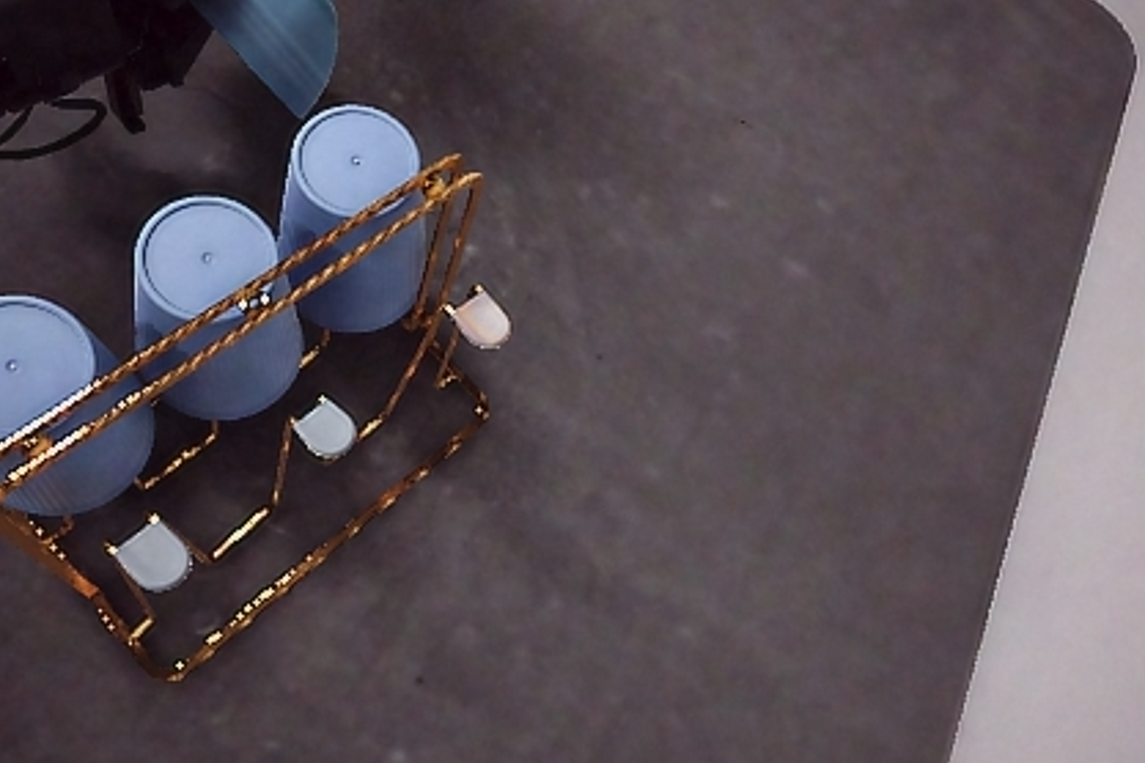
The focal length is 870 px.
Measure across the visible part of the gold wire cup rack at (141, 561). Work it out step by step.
Real size ≈ 22.8 cm
Edges: (63, 579), (488, 296)
Apparent size = √((488 - 63)² + (579 - 296)²) = 511 px
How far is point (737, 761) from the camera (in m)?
0.479
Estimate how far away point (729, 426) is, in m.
0.553
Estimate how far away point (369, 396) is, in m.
0.507
